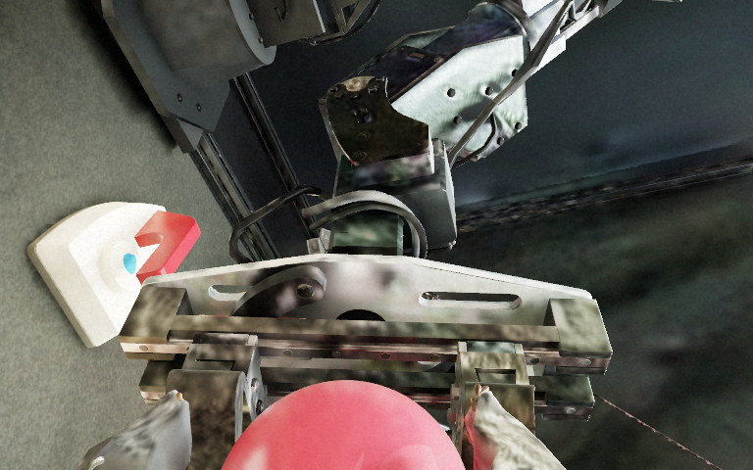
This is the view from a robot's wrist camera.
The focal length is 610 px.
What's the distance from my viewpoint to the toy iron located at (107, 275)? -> 394 millimeters.
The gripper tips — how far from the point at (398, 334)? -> 65 millimeters.
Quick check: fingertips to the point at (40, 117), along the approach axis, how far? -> 287 millimeters.
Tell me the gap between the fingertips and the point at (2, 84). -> 364 millimeters.
